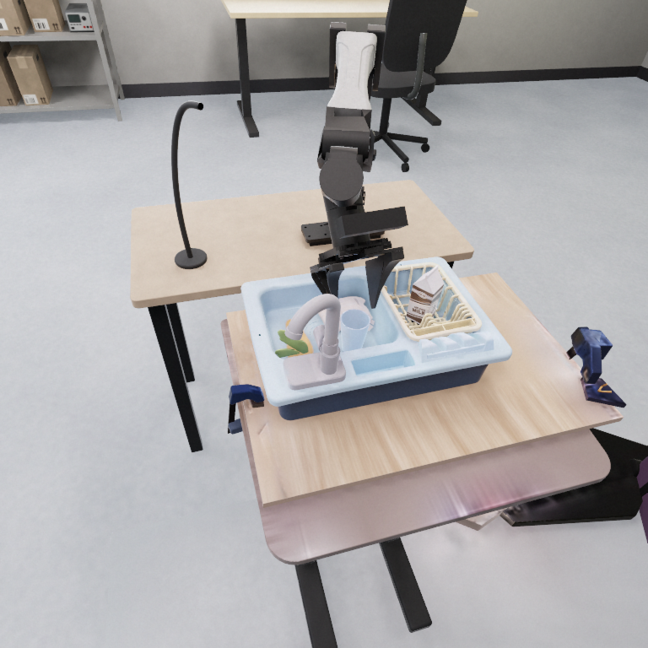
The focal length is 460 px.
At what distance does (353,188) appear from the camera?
23.03 inches

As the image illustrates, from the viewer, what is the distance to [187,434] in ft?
4.450

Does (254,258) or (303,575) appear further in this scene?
(303,575)

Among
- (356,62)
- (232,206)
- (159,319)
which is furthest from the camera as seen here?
(232,206)

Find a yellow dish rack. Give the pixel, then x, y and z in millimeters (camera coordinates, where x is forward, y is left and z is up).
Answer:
(430, 324), at (771, -181, -1)

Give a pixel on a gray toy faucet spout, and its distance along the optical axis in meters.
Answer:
(332, 314), 0.574 meters

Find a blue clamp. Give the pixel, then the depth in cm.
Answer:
(590, 342), 75.7 cm

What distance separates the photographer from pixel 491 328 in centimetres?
75.3

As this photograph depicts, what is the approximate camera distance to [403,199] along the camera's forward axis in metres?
1.279

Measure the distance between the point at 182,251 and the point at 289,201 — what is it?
35.0 centimetres

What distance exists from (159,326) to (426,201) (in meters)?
0.785

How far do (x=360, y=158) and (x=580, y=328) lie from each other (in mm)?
483

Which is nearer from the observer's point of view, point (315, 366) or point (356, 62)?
point (315, 366)

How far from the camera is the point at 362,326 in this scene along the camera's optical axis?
0.758 m

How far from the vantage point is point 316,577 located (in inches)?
44.50

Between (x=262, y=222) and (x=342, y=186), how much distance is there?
2.002 ft

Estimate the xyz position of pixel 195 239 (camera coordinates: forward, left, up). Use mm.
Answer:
(1096, 309, 204)

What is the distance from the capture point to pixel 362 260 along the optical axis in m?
1.064

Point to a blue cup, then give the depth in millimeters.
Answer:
(361, 321), 754 millimeters

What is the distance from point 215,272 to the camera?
1.008 metres

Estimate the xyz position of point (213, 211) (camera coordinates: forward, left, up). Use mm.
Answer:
(1190, 287, 294)
